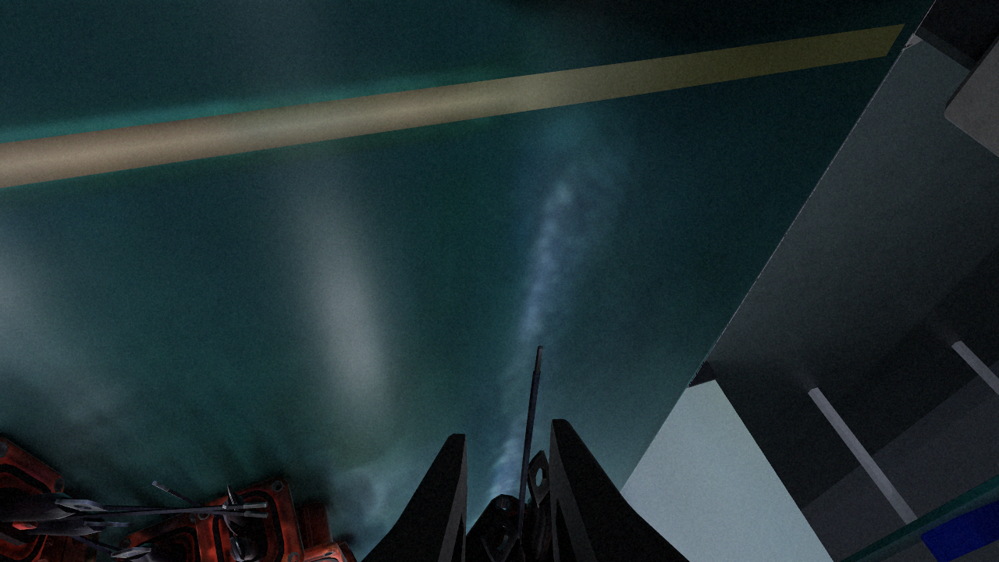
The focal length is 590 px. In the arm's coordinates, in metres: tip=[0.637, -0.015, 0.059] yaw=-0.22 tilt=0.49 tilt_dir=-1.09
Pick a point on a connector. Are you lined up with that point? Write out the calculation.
Connector: pixel (23, 503)
Spot straight below the gripper: (417, 203)
Offset right in the picture: about -0.131 m
Offset up in the picture: about -0.058 m
Picture right, in the arm's axes = (cos(yaw), sin(yaw)) = (cos(-0.22), sin(-0.22)) = (0.976, -0.218)
Picture up, in the arm's axes = (-sin(yaw), cos(yaw)) = (0.218, 0.976)
Move = offset right * picture right + offset up * picture up = -0.131 * (0.976, -0.218) + (-0.058) * (0.218, 0.976) = (-0.140, -0.028) m
Target = tip + move = (0.637, -0.015) + (-0.140, -0.028) = (0.497, -0.043) m
Length of the move = sqrt((-0.140)^2 + (-0.028)^2) = 0.143 m
Lined up (within 0.02 m)? 0.143 >= 0.02, so no
